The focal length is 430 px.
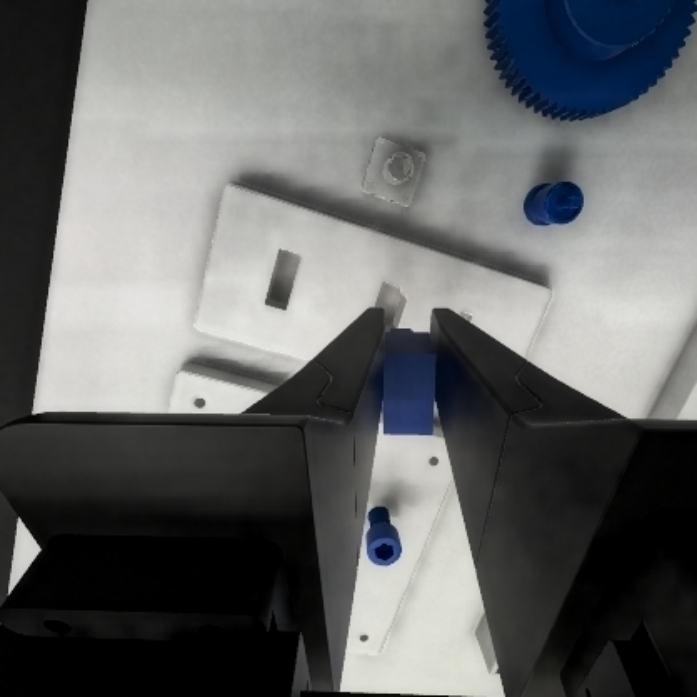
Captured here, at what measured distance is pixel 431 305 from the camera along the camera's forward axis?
0.147m

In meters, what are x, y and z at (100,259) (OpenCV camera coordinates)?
(-0.083, -0.030, 0.147)

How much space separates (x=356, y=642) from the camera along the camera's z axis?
0.621ft

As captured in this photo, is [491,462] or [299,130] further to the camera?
[299,130]

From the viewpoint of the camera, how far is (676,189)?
146 mm

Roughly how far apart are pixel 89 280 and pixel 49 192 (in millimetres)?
32

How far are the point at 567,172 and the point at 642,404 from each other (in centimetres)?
9.9

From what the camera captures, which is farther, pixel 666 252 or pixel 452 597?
pixel 452 597

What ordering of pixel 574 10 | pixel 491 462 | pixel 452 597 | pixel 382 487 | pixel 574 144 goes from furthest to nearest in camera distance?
pixel 452 597 → pixel 382 487 → pixel 574 144 → pixel 574 10 → pixel 491 462

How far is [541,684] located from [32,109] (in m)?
0.194

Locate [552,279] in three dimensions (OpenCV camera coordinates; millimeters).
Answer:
(76, -26, 154)

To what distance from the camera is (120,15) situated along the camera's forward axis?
0.416ft

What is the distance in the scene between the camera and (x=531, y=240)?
150 mm

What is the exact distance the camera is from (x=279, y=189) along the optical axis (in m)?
0.142

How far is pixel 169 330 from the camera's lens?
15.5 cm

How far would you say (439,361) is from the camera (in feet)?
0.303

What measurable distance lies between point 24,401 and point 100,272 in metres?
0.063

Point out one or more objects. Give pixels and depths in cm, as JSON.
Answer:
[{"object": "blue block", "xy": [412, 414], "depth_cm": 10.1}, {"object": "small blue fastener", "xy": [376, 539], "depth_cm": 15.1}]
